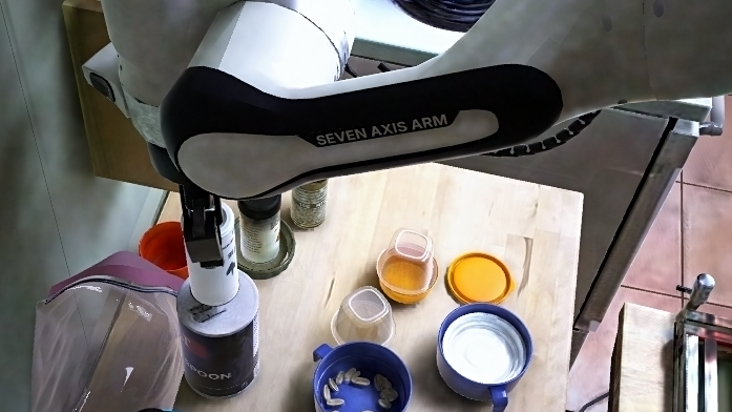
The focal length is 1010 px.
Between the blue plastic cup @ 393,370 and pixel 329,169, the greater distance from the camera belongs to the blue plastic cup @ 393,370.
Between the clear cup @ 412,256 and pixel 693,206, the greater distance from the camera belongs to pixel 693,206.
Between pixel 513,3 and the dark lid jar @ 265,242, the greater distance from the camera belongs to the dark lid jar @ 265,242.
The distance from the clear cup @ 412,256 to the spice jar @ 308,199 is 153 millimetres.
In this image, the depth of the orange lid @ 497,282 is roughly 1231 millimetres.
Going straight from pixel 693,206 to the blue plastic cup @ 393,370 covers 1622 millimetres.
Seen from the camera, the spice jar @ 308,199 lies at a depth of 1218 millimetres.
